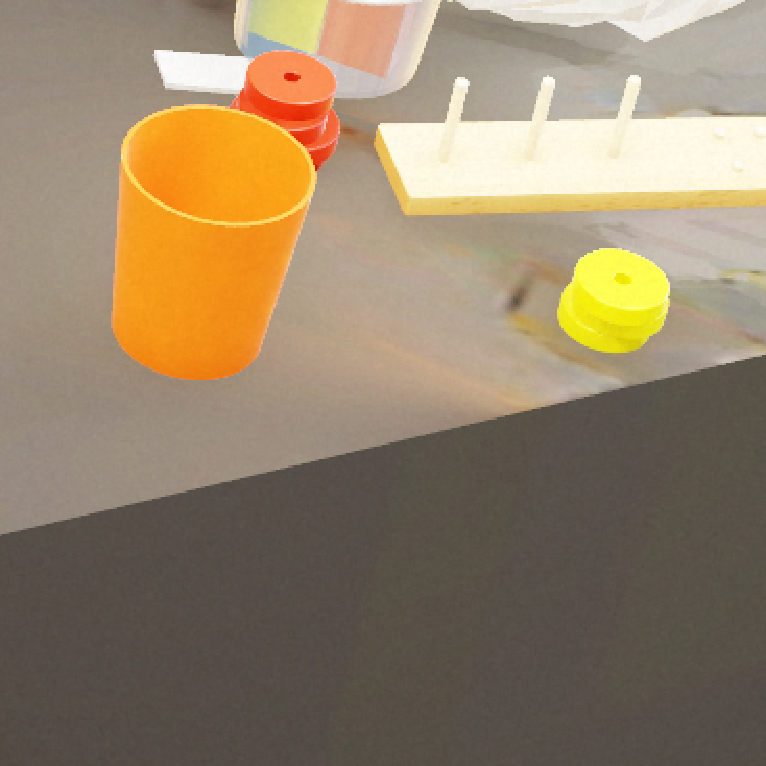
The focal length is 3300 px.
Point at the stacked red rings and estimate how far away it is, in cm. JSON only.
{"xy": [291, 88], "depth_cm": 141.6}
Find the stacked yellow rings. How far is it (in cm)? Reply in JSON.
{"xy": [595, 291], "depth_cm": 135.1}
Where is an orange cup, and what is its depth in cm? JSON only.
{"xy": [220, 293], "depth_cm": 128.3}
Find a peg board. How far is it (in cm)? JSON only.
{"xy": [522, 178], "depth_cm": 143.8}
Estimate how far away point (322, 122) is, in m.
1.418
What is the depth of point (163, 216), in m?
1.264
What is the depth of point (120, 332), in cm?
132.2
